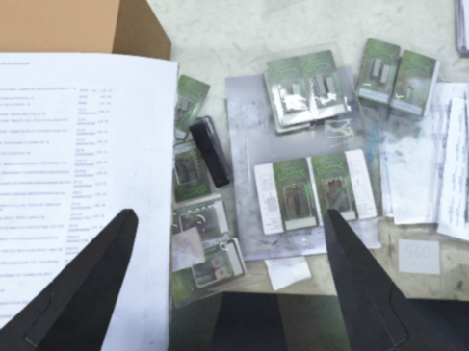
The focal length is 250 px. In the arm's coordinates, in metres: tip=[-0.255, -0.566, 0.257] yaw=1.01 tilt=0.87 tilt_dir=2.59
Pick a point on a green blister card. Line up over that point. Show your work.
Green blister card: pixel (291, 210)
Where the gripper would land: (246, 190)
Gap right in the image ≈ 0.066 m
Gap up in the image ≈ -0.028 m
Image right, in the arm's axes = (cos(yaw), sin(yaw)) = (cos(1.01), sin(1.01)) = (0.532, 0.847)
Image up, in the arm's axes = (-sin(yaw), cos(yaw)) = (-0.847, 0.532)
Move = gap right × image right + gap up × image up = 0.066 × (0.532, 0.847) + (-0.028) × (-0.847, 0.532) = (0.059, 0.041) m
Target = tip + move = (-0.255, -0.566) + (0.059, 0.041) = (-0.196, -0.525) m
Distance to move = √(0.059² + 0.041²) = 0.072 m
Already lined up (within 0.02 m)? 0.072 ≥ 0.02, so no
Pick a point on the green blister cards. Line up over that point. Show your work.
Green blister cards: pixel (321, 89)
Where the gripper would land: (246, 190)
Gap right in the image ≈ 0.113 m
Gap up in the image ≈ 0.149 m
Image right, in the arm's axes = (cos(yaw), sin(yaw)) = (cos(1.01), sin(1.01)) = (0.532, 0.847)
Image up, in the arm's axes = (-sin(yaw), cos(yaw)) = (-0.847, 0.532)
Move = gap right × image right + gap up × image up = 0.113 × (0.532, 0.847) + 0.149 × (-0.847, 0.532) = (-0.066, 0.175) m
Target = tip + move = (-0.255, -0.566) + (-0.066, 0.175) = (-0.321, -0.391) m
Distance to move = √((-0.066)² + 0.175²) = 0.187 m
Already lined up (within 0.02 m)? 0.187 ≥ 0.02, so no
